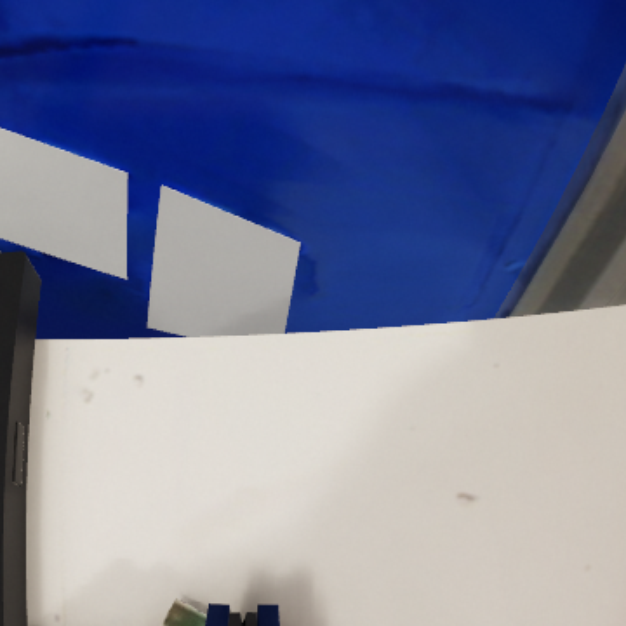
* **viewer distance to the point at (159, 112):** 139 millimeters.
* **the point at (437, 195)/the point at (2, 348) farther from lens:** The point at (437, 195).
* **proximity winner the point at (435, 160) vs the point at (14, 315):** The point at (14, 315).
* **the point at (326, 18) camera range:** 119 millimeters.
